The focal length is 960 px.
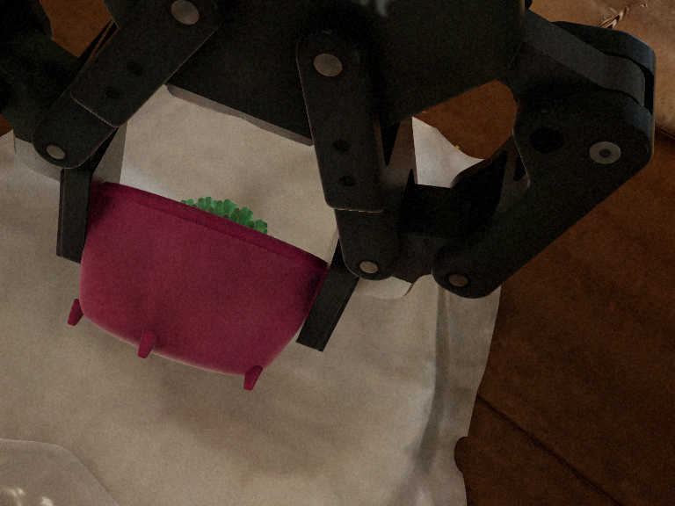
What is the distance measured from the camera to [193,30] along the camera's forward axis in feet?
0.527

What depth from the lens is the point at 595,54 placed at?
170mm

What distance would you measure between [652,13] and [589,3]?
0.027 metres

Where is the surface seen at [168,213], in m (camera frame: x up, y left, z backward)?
(0.009, 0.036, -0.206)

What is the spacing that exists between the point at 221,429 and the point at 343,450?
3.5 cm

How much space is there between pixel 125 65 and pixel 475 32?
6.2 cm

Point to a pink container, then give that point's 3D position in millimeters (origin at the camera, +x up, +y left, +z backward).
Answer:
[215,266], at (-3, 26, -205)

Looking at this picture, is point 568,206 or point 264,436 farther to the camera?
point 264,436

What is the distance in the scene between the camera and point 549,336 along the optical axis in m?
0.332

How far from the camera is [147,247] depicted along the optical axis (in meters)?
0.206

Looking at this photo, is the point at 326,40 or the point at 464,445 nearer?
the point at 326,40

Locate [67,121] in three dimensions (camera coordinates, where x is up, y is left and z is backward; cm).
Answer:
(2.6, 5.4, -19.2)

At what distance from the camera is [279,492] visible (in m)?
0.264

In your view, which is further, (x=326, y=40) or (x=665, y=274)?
(x=665, y=274)

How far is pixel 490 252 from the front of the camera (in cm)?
19.2

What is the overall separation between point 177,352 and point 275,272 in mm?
28

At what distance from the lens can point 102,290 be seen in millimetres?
211

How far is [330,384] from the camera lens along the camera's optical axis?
0.945 feet
